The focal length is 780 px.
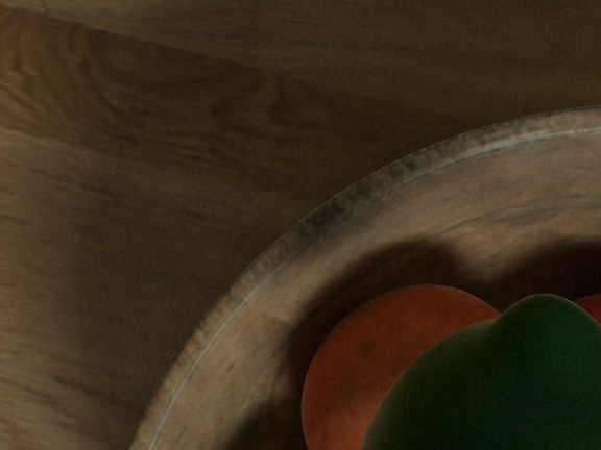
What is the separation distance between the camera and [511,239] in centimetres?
27.3

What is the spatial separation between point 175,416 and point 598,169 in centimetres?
14.8

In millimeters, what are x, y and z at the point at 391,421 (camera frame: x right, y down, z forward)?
(15, 33, 130)

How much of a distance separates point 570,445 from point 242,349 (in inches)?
5.68

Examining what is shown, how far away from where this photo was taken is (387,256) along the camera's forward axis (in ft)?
0.849

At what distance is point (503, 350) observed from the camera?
12.2 centimetres

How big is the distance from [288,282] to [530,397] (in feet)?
0.408

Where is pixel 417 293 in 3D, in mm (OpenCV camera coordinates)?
(37, 22, 247)

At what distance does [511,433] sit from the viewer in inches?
4.45

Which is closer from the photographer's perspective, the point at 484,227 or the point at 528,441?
the point at 528,441

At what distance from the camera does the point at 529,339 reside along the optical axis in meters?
0.120

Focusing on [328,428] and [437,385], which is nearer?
[437,385]

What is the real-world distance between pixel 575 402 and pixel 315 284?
0.453 ft

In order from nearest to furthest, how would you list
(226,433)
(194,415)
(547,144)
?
(547,144)
(194,415)
(226,433)

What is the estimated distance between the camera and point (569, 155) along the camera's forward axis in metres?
0.228

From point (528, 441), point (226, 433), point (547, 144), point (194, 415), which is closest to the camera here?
point (528, 441)

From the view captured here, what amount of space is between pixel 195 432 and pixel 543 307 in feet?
0.504

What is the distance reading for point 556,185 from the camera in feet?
0.808

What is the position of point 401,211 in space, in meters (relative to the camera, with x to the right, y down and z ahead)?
(0.031, -0.004, 0.235)

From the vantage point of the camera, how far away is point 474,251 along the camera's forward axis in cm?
27.5

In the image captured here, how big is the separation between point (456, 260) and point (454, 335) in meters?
0.141

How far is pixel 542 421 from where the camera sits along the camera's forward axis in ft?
0.370

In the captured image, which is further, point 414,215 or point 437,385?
point 414,215
